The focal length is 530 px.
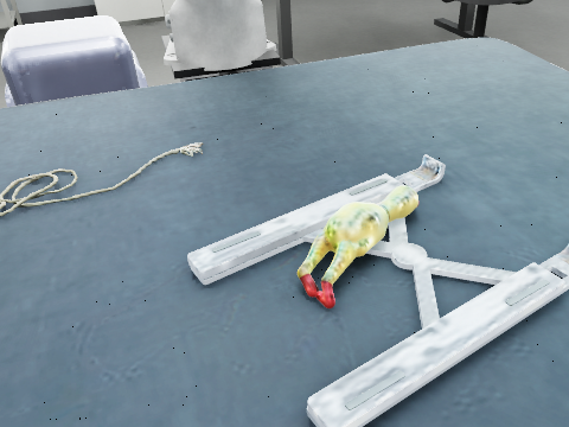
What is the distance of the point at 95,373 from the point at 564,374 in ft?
1.017

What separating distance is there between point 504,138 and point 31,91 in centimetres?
75.4

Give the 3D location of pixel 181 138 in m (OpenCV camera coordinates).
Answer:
(-0.125, -0.092, 0.654)

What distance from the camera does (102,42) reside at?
3.018 feet

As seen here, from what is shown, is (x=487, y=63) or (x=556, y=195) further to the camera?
(x=487, y=63)

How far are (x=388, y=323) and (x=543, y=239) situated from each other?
0.574 feet

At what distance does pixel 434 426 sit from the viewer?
0.315 m

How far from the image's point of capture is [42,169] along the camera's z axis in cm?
60.7

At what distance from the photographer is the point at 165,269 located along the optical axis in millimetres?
449

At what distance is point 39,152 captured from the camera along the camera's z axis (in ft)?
2.104

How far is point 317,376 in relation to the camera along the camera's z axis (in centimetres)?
35.0

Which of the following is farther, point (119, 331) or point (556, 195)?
point (556, 195)

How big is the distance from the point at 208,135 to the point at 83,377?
36.2 cm

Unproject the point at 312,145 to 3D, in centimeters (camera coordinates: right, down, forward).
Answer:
(3.3, -8.0, 62.2)

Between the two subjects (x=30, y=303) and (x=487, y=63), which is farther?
(x=487, y=63)

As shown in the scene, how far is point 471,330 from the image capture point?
0.353 meters

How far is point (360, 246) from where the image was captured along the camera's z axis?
41.9 centimetres
